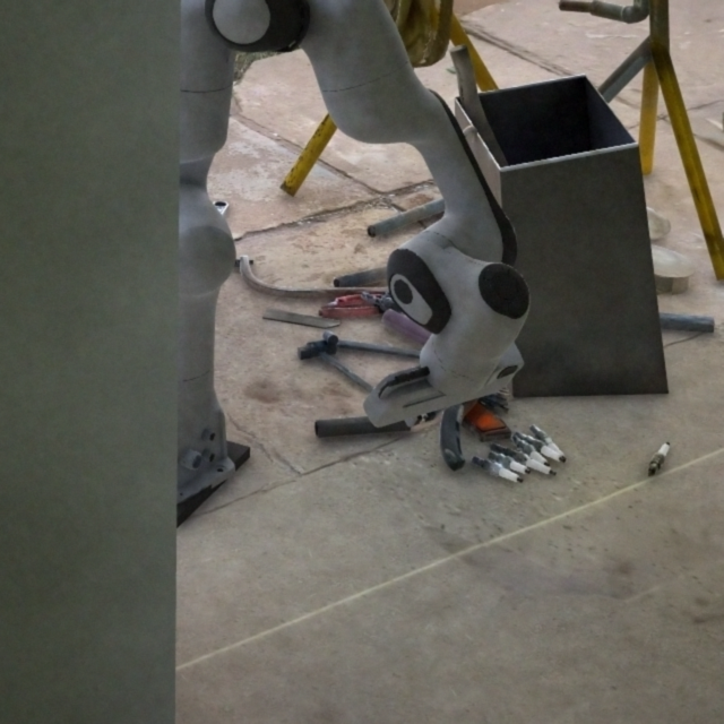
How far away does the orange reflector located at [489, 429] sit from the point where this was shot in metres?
3.13 metres.

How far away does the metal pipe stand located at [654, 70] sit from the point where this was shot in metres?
3.65 metres.

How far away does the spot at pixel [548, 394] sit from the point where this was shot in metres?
3.24 metres.

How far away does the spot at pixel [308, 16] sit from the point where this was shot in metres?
2.65 metres.

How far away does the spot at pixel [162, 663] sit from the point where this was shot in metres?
2.40 metres.

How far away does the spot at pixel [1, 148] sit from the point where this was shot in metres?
2.01 metres.

